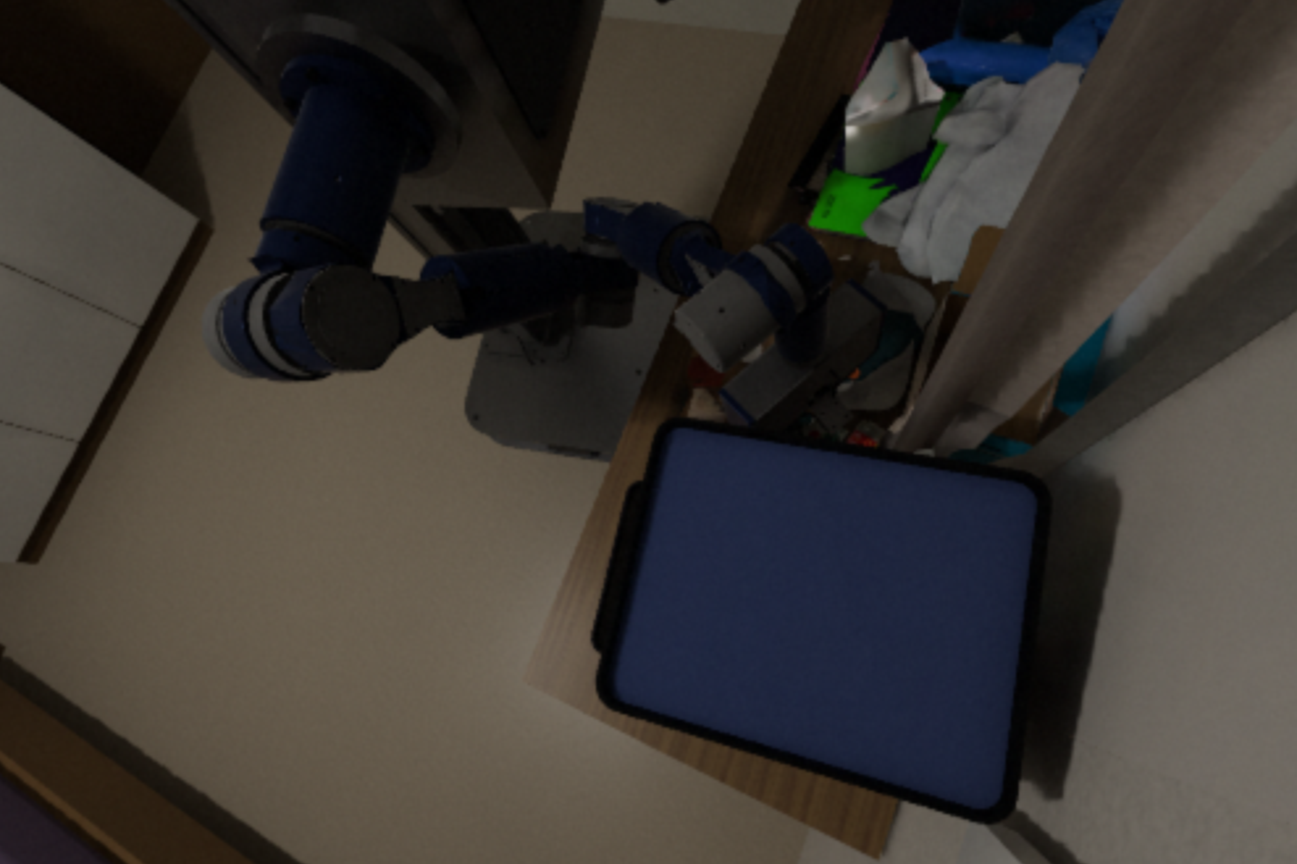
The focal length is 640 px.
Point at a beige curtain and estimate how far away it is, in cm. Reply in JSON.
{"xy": [1114, 174], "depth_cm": 20.2}
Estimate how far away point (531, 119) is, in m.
0.597
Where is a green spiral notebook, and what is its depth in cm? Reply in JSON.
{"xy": [836, 206], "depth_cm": 77.0}
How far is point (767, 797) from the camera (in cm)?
66.2
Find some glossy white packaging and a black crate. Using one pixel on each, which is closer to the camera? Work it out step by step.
Glossy white packaging: pixel (912, 108), depth ≈ 68.1 cm
Black crate: pixel (970, 812), depth ≈ 30.4 cm
Compare the depths: 30.4 < 68.1
Closer: black crate
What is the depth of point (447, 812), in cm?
149.1
